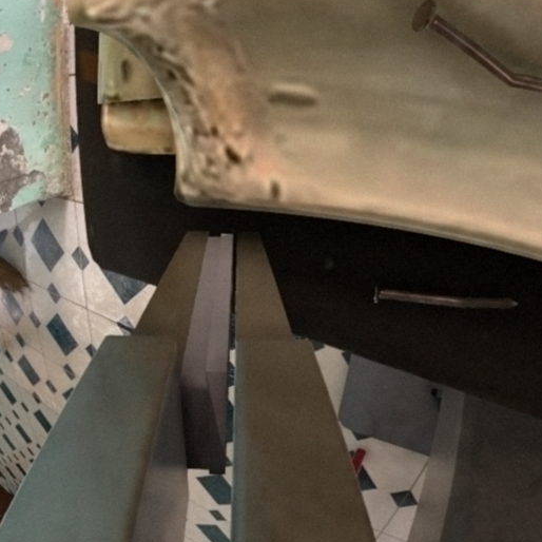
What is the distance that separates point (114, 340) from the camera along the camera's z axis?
3.3cm

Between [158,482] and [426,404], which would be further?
[426,404]

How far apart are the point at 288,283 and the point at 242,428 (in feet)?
0.259

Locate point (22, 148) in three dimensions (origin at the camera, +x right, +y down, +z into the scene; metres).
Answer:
(-0.514, -0.278, 0.723)

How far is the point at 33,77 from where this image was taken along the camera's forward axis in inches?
27.12

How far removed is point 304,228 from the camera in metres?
0.096

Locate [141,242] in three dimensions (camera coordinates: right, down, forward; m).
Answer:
(-0.040, -0.009, 0.121)

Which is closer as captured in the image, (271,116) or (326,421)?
(326,421)

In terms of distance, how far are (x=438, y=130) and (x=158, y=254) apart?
0.294 ft

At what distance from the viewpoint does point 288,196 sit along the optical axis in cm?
6.7

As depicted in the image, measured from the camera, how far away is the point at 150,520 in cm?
2.2

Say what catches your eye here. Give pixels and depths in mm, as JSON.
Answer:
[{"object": "brown grass broom", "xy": [0, 271], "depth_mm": 1149}, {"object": "long bent nail", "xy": [463, 302], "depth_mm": 82}]

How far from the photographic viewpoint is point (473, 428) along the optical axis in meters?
0.298

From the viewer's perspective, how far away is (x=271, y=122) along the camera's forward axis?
0.065m

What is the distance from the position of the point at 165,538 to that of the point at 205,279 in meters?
0.037

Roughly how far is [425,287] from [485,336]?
0.019 meters

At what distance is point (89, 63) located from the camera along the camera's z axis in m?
0.105

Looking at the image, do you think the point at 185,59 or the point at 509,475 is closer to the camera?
the point at 185,59
